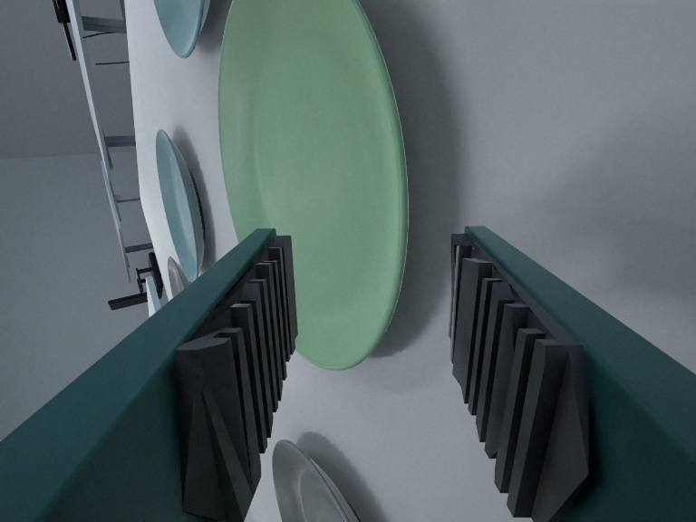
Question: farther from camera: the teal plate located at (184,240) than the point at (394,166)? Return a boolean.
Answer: True

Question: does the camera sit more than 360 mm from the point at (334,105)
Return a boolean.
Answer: False

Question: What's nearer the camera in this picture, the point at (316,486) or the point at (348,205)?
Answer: The point at (348,205).

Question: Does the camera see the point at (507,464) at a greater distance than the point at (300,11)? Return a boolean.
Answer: False

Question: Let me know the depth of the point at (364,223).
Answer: 153 mm.

